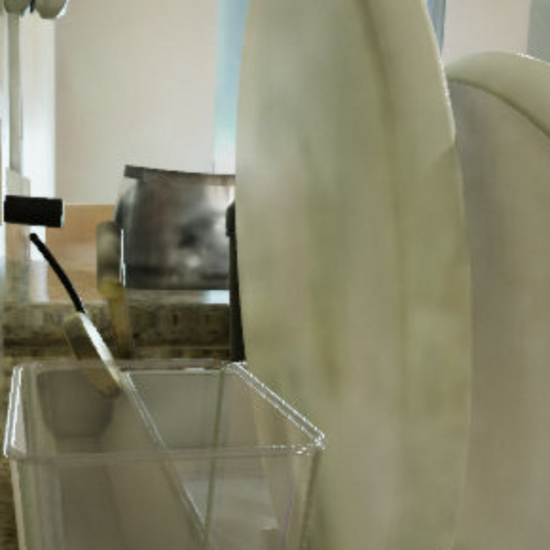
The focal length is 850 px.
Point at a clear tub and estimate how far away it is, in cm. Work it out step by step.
Location: (148, 484)
Endpoints: (17, 520), (310, 520)
Apparent span = 310 - 17 = 293 px
Physical span ≈ 4.6 cm
Distance from the camera = focal length × physical span / apparent span = 850 × 4.6 / 293 = 13.3 cm
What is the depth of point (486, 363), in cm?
22.4
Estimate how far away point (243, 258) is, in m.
0.416
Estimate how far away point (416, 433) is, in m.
0.203
